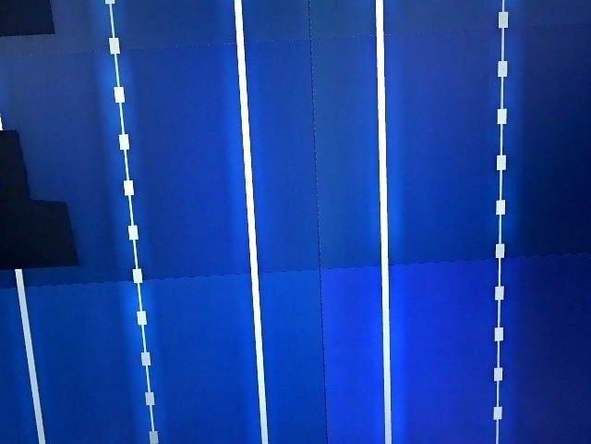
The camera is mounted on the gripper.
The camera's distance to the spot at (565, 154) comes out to 9.9 cm.
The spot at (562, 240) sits 10.2 cm from the camera.
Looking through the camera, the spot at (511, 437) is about 10.9 cm away.
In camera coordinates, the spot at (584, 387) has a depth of 10.8 cm.
